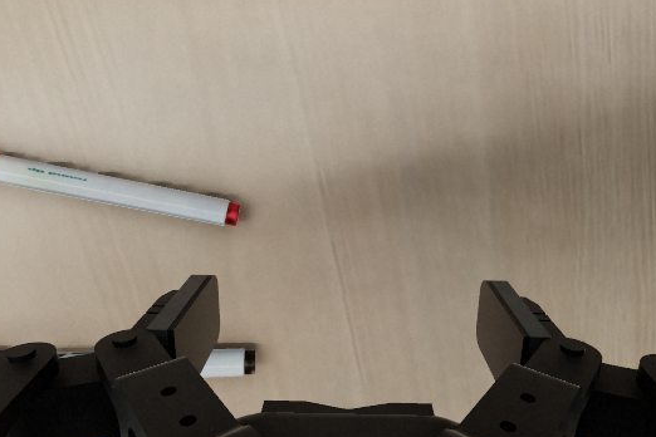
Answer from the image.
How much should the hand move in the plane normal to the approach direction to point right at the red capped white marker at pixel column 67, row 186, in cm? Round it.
13 left / 2 up

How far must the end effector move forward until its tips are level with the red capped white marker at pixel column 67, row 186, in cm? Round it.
8

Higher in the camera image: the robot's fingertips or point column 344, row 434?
the robot's fingertips

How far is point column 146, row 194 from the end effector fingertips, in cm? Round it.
13

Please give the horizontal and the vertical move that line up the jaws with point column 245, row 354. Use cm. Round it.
6 left / 8 down

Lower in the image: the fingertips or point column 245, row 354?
point column 245, row 354

